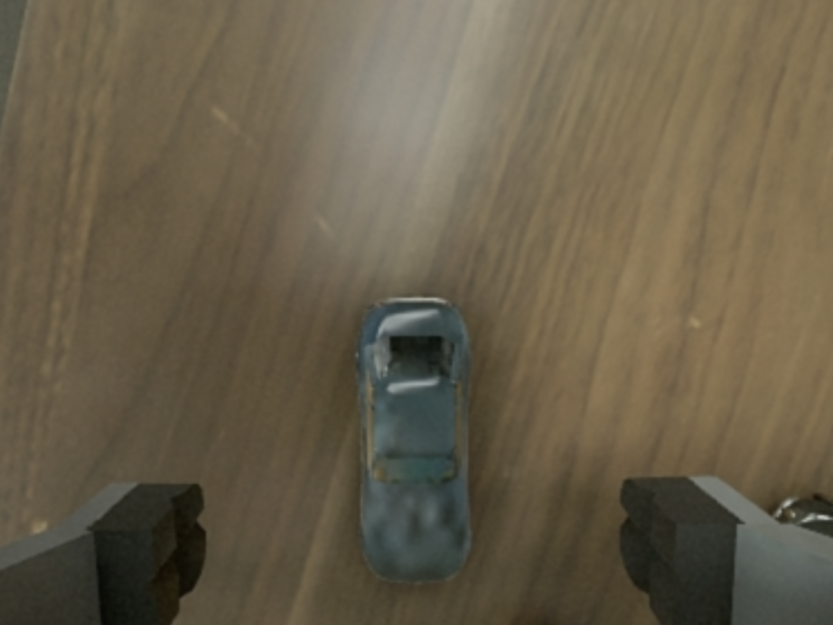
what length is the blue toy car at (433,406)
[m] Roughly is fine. 0.07 m
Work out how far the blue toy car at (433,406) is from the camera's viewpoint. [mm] 110 mm
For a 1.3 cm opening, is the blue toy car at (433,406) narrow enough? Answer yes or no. No
